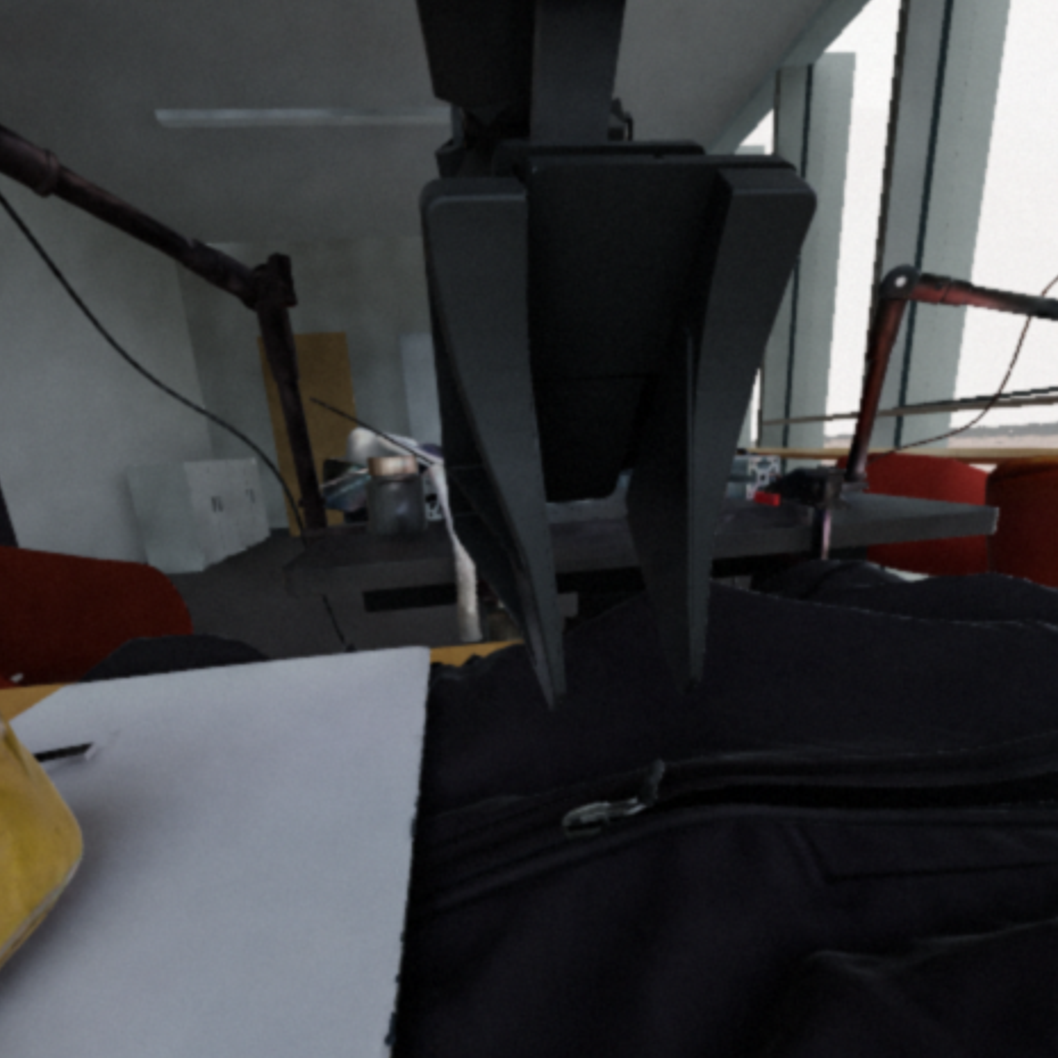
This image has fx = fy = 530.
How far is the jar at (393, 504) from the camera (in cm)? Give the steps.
Actual span ~ 5.6 cm
Edge pixels: (366, 507), (425, 501)
Apparent span = sqrt((425 - 366)**2 + (507 - 501)**2) = 59 px
Depth = focal length * actual span / apparent span = 530 * 5.6 / 59 = 50.3 cm
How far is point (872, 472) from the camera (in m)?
1.69
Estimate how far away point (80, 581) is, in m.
1.37
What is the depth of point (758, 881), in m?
0.13
